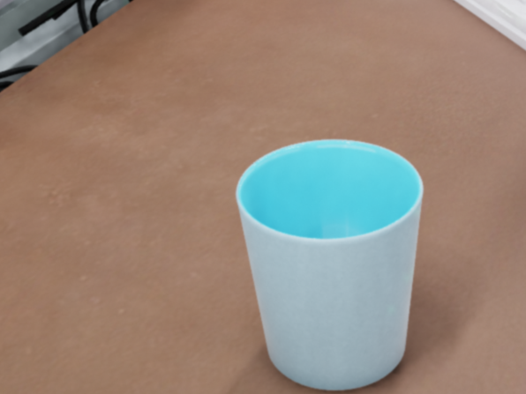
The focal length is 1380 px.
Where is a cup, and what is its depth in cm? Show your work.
Location: (349, 258)
Edges: (318, 140), (369, 384)
Size in pixels = sqrt((369 - 318)**2 + (384 - 140)**2) = 249 px
Actual size ~ 10.2 cm
Distance = focal length * actual size / size in pixels = 1380 * 10.2 / 249 = 56.5 cm
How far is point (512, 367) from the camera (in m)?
0.569
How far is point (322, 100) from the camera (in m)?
0.783
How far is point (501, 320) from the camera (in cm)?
59.7
